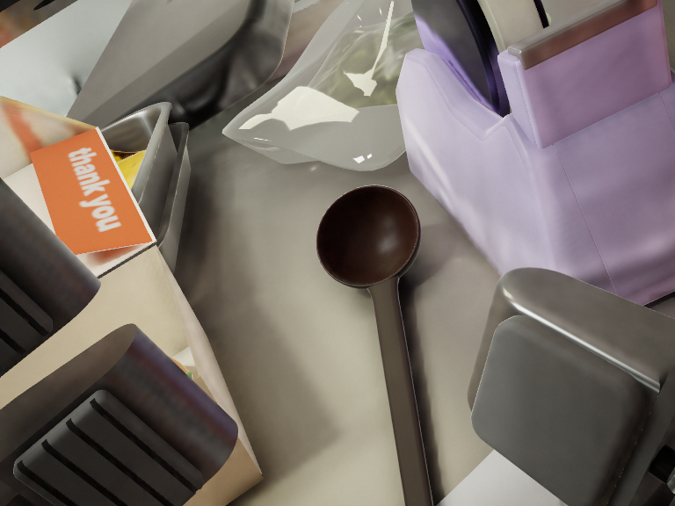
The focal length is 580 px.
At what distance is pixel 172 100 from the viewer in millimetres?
506

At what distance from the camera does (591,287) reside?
0.253ft

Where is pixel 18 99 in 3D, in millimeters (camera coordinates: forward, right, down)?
(1302, -717, -345)

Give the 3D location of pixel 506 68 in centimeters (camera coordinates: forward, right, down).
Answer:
(16.1, 4.7, -5.1)

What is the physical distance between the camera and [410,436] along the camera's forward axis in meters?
0.169

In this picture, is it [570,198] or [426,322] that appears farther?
[426,322]

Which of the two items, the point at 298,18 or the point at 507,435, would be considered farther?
the point at 298,18

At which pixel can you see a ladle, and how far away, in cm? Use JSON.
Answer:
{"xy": [382, 245], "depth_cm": 25.9}

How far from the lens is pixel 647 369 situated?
6.2 cm

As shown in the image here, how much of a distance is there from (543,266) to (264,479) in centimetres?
11.2

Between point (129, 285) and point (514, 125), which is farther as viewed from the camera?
point (129, 285)

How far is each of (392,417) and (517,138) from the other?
0.303 ft

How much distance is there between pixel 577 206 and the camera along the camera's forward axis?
0.170m

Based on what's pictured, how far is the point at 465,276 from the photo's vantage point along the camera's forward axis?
0.752 feet

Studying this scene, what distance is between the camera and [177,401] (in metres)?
0.080

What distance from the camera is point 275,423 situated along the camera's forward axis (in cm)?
20.7

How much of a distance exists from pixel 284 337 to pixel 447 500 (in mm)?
110

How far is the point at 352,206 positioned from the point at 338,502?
0.423ft
